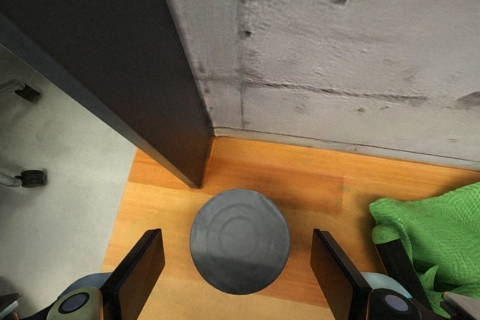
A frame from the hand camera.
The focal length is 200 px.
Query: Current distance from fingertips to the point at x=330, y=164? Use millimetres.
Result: It's 93 millimeters.
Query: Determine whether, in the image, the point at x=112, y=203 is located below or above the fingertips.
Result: The point at x=112, y=203 appears above the fingertips in the image.
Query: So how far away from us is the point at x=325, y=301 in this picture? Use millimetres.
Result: Looks like 134 millimeters.
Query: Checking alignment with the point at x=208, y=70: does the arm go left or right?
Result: Left, that's it.
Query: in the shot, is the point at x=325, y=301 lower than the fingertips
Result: Yes.
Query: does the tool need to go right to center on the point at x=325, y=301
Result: yes
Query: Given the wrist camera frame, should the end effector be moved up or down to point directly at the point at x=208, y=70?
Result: Up, as the camera sees it.
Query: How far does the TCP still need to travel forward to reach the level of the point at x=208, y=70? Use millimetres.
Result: Still 7 millimeters.
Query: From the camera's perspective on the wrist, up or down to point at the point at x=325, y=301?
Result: In the picture, down.
